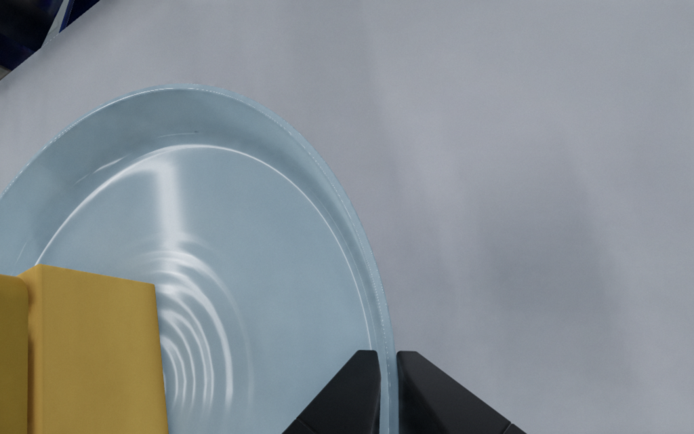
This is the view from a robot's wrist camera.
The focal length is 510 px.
**What's the camera depth reading for the spot at pixel (289, 2)? I need it in millimetres. Reply in plain English.**
Estimated at 317 mm.

**Along the viewing direction, how far away is the spot at pixel (332, 304)? I need it in millimetres. Reply in plain English.**
131 mm from the camera.

**i need the depth for the spot at pixel (298, 47)
I need it in millimetres. Reply in plain English.**
The spot at pixel (298, 47) sits about 302 mm away.

